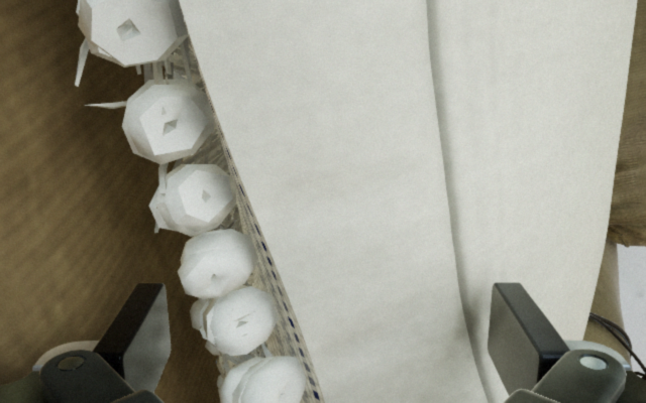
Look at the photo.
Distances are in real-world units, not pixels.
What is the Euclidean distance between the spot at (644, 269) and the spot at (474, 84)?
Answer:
The distance is about 1241 mm.
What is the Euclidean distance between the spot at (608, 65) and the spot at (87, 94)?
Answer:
The distance is about 156 mm.
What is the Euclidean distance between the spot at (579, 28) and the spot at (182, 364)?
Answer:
The distance is about 162 mm.
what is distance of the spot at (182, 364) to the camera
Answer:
Approximately 210 mm.
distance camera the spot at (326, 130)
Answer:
Somewhere near 119 mm.
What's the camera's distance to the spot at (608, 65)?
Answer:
About 194 mm from the camera.
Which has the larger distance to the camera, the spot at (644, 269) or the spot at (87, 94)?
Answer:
Looks like the spot at (644, 269).
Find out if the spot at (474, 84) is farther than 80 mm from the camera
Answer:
yes
